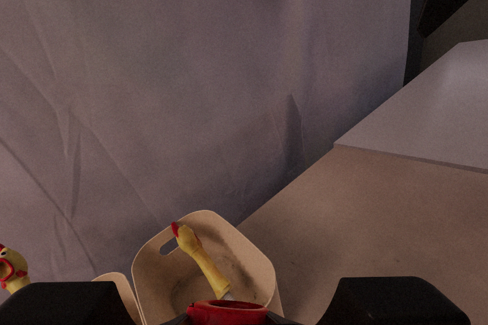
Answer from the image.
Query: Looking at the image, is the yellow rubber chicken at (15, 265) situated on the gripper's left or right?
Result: left
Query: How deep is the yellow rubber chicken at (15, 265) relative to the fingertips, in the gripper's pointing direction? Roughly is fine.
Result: approximately 18 cm
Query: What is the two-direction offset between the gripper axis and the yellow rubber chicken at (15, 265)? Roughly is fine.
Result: 33 cm to the left, then 11 cm down
